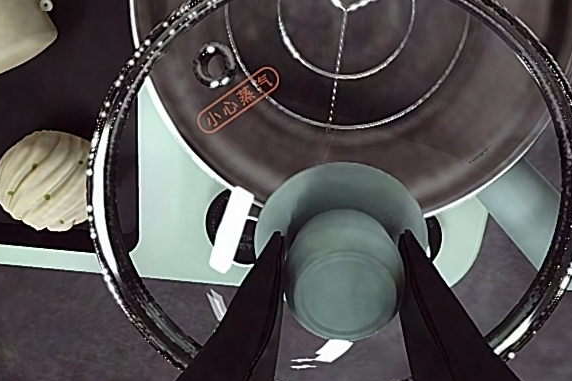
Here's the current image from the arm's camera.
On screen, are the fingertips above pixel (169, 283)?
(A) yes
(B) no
(A)
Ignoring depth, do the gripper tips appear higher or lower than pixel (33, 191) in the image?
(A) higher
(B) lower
(B)
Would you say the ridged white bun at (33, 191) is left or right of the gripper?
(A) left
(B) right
(A)
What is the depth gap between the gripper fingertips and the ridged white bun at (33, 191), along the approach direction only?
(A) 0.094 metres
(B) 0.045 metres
(A)
